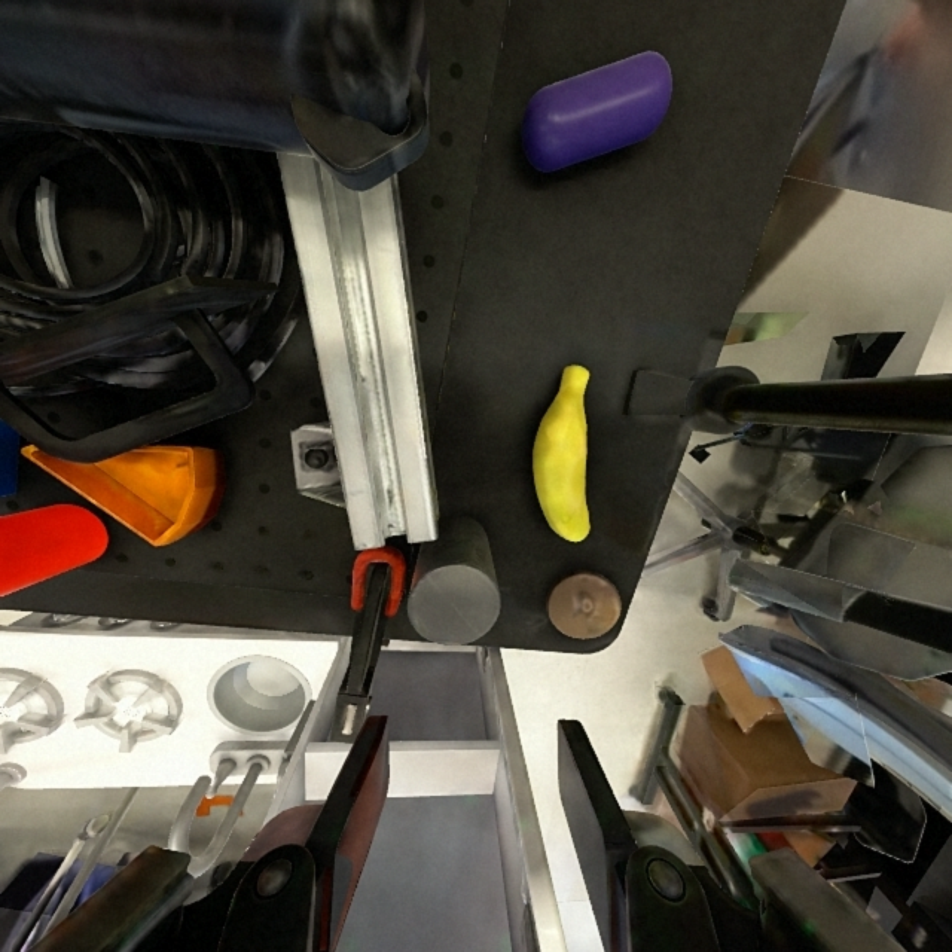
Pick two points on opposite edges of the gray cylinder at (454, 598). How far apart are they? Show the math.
Physical size ≈ 7.3 cm
Edge pixels: (454, 514), (454, 645)
Apparent size = 645 - 514 = 131 px
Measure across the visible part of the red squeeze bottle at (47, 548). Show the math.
Physical size ≈ 3.3 cm
Edge pixels: (32, 510), (57, 573)
Apparent size = √((57 - 32)² + (573 - 510)²) = 68 px
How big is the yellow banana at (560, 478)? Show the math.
Physical size ≈ 8.6 cm
Edge pixels: (560, 386), (561, 536)
Apparent size = √((561 - 560)² + (536 - 386)²) = 150 px
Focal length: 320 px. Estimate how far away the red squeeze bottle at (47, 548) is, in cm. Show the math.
Distance = focal length · physical size / apparent size = 320 · 3.3 / 68 = 15.5 cm
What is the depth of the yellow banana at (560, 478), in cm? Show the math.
Distance = focal length · physical size / apparent size = 320 · 8.6 / 150 = 18.3 cm
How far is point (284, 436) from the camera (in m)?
0.17
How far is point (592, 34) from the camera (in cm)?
15.4
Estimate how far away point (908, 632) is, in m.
0.36
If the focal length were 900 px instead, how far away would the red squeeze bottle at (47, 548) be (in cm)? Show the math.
Distance = focal length · physical size / apparent size = 900 · 3.3 / 68 = 43.7 cm
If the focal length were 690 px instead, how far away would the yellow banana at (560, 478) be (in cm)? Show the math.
Distance = focal length · physical size / apparent size = 690 · 8.6 / 150 = 39.6 cm
